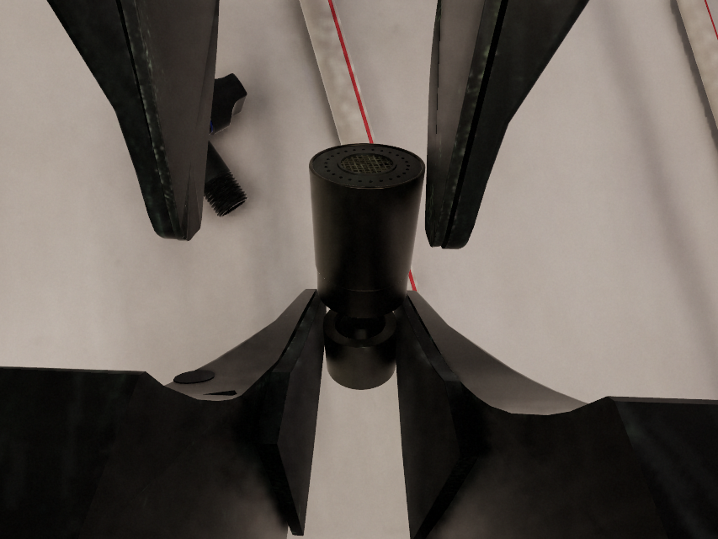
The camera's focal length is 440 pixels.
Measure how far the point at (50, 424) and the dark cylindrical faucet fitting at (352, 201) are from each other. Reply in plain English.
The distance from the point at (50, 424) to the dark cylindrical faucet fitting at (352, 201) is 77 mm.
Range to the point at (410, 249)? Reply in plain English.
The distance between the lens and the point at (410, 249) is 117 mm.
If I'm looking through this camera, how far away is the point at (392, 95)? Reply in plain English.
Looking through the camera, the point at (392, 95) is about 308 mm away.
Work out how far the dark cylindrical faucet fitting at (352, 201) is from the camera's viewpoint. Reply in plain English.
From where the picture was taken, the dark cylindrical faucet fitting at (352, 201) is about 101 mm away.
